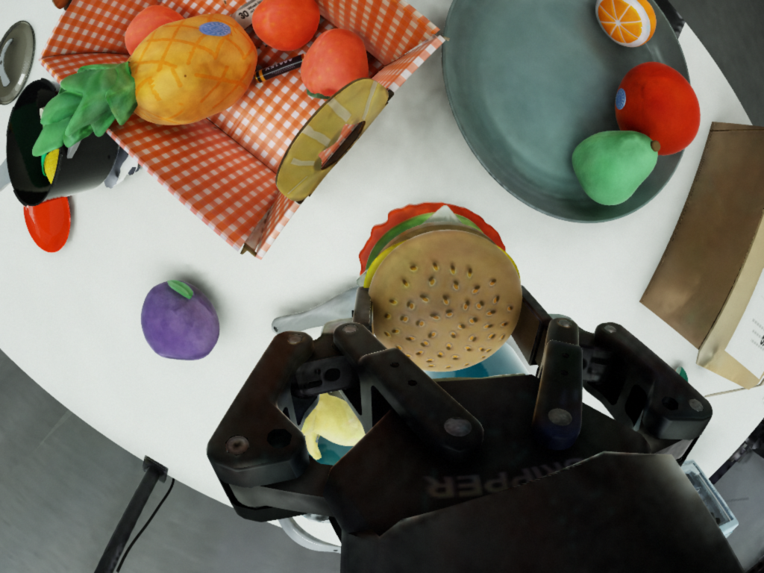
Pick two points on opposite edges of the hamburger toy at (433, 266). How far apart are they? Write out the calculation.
Physical span ~ 8.0 cm
Edge pixels: (412, 203), (468, 366)
Apparent span = sqrt((468 - 412)**2 + (366 - 203)**2) = 172 px
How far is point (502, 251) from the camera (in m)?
0.15
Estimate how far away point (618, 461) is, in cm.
3.8
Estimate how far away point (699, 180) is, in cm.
27.1
